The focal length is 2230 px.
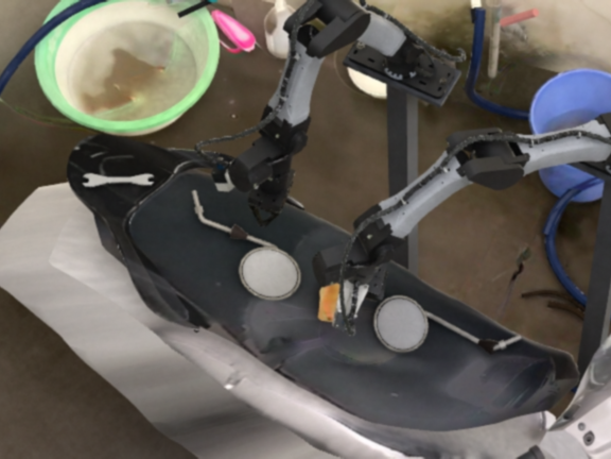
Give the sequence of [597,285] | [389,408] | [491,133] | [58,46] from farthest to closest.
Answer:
[58,46] → [597,285] → [389,408] → [491,133]

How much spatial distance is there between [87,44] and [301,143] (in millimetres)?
1577

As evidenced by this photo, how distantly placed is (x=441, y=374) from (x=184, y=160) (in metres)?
0.662

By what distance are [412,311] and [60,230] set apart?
76.3 centimetres

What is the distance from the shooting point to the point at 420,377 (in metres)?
4.191

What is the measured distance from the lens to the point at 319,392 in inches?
164.81

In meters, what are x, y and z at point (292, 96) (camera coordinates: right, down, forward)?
(-0.023, -0.235, 3.927)

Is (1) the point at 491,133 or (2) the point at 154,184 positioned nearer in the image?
(1) the point at 491,133

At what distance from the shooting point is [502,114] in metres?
5.315

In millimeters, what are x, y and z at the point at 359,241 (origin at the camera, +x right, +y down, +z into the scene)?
(95, 22, 3955)

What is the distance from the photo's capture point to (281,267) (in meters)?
4.196

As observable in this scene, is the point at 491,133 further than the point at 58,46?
No

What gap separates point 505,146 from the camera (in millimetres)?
3868

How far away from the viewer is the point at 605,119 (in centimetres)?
398.0

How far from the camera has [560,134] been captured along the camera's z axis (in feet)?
12.843

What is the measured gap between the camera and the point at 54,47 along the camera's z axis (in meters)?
5.370

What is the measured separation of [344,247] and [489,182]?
291 millimetres
